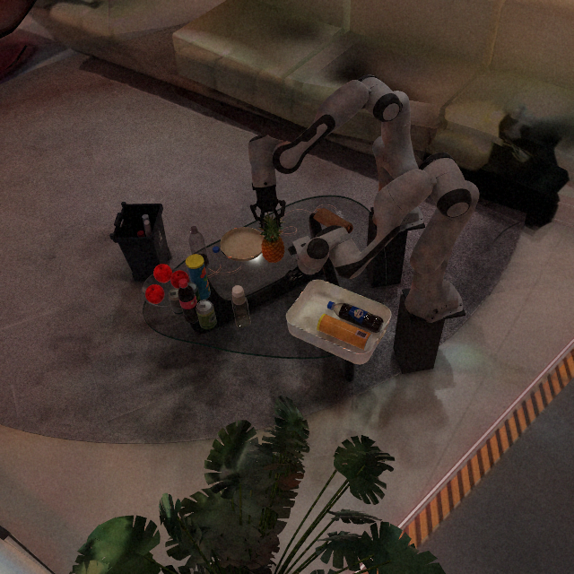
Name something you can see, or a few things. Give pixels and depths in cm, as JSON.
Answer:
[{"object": "potted plant", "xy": [246, 549], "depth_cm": 173.8}, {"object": "beige plate", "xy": [241, 239], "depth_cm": 269.2}, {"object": "orange chips can", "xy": [341, 327], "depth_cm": 226.7}, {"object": "black trash bin", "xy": [131, 230], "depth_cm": 304.2}, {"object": "green drink can", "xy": [208, 312], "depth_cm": 230.0}, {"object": "cola bottle", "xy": [187, 300], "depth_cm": 228.5}]

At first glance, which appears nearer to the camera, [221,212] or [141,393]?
[141,393]

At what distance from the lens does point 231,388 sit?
104.24 inches

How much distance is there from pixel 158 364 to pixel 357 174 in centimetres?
160.8

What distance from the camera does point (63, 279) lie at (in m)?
3.127

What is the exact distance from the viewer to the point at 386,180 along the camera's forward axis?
2.535 meters

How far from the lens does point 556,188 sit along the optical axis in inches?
121.19

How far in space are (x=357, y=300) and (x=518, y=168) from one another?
1.421 metres

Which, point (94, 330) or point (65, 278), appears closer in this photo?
point (94, 330)

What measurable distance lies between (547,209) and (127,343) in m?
2.221

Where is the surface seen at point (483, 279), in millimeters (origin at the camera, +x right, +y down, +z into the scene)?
(957, -37, 2964)

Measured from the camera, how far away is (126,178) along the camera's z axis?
142.76 inches

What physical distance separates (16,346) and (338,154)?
206.9 cm

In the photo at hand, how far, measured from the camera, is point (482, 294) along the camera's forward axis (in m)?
2.903

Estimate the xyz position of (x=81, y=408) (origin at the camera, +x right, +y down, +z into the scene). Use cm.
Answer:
(-88.7, 52.4, 262.8)

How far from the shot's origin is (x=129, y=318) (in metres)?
2.933

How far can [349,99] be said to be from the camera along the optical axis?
2.120 meters

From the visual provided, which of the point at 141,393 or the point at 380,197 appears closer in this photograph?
the point at 380,197
